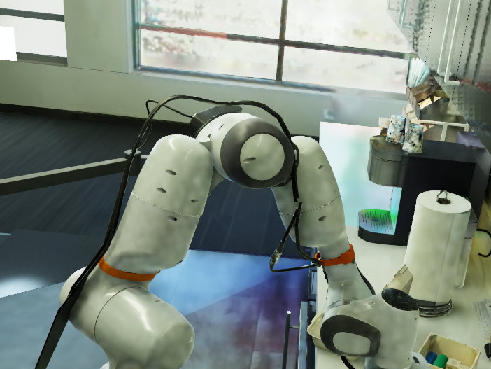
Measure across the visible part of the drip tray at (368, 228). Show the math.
Real span: about 12.7 cm
Edges: (356, 224), (393, 228)
Span in the image = sqrt((393 - 356)^2 + (228 - 224)^2) = 37 px
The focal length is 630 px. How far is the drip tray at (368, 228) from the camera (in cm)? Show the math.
Depth = focal length * real span / span in the image = 630 * 12.7 / 37 = 216.2 cm
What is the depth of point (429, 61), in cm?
187.4
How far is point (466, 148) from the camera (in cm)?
214.5
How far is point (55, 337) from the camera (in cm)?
100.0
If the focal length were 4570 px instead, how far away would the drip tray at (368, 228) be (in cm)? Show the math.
Depth = focal length * real span / span in the image = 4570 * 12.7 / 37 = 1568.6 cm
